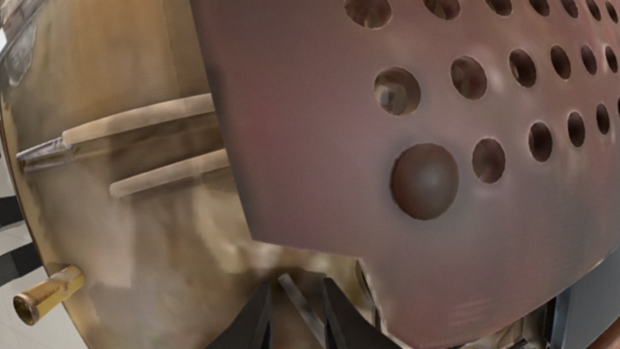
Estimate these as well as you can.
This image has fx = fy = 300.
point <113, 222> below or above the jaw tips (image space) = Above
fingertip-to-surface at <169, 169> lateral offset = Left: 2 inches
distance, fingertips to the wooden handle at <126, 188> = 3 inches
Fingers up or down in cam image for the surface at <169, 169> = Up
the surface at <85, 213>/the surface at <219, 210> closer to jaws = The surface at <219, 210>
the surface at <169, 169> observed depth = 4 inches
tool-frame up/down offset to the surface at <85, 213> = Up: 1 inch
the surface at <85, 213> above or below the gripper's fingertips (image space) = Above
